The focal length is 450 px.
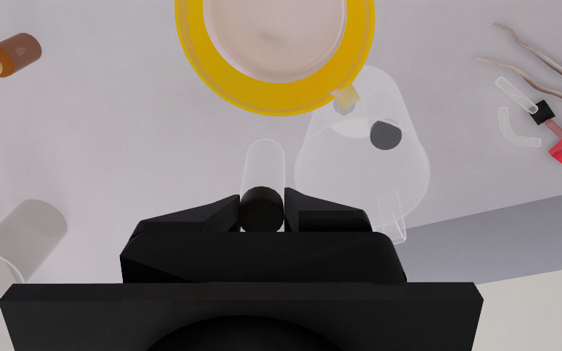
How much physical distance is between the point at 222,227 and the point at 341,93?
146 millimetres

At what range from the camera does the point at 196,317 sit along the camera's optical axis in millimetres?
97

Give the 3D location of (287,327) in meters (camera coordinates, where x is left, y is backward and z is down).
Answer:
(-0.001, -0.096, 0.032)

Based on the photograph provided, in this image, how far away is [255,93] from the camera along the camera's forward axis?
0.288 metres

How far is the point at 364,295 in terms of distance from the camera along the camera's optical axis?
9.7 cm

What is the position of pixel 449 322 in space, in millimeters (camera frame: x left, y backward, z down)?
(-36, -98, 32)

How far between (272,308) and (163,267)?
0.031 metres

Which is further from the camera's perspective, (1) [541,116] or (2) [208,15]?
(1) [541,116]

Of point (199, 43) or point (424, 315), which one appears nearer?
point (424, 315)

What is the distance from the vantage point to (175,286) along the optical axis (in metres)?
0.099

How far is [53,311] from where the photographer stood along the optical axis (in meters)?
0.096

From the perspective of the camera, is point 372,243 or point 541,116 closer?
point 372,243

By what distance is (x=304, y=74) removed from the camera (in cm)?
28.8

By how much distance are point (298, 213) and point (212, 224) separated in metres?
0.029

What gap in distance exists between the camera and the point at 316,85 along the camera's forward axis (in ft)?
0.920

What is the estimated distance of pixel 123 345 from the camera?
0.330 ft

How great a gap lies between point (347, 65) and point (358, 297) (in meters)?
0.195
